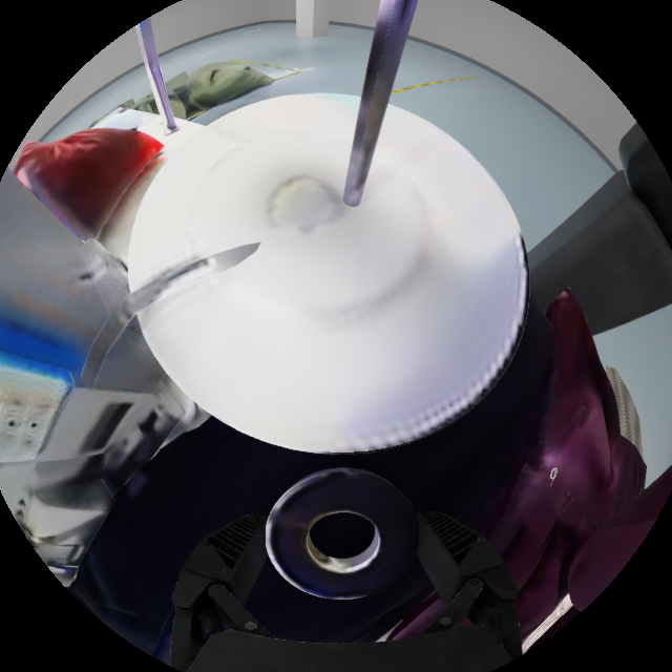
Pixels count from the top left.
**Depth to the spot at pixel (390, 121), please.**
Somewhere near 10.8 centimeters.

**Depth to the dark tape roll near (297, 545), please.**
Somewhere near 10.4 centimeters.

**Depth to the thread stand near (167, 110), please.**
Somewhere near 20.2 centimeters.

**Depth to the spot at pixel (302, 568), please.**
Somewhere near 9.9 centimeters.

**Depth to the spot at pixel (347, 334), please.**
Somewhere near 8.4 centimeters.

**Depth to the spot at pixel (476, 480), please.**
Somewhere near 14.7 centimeters.

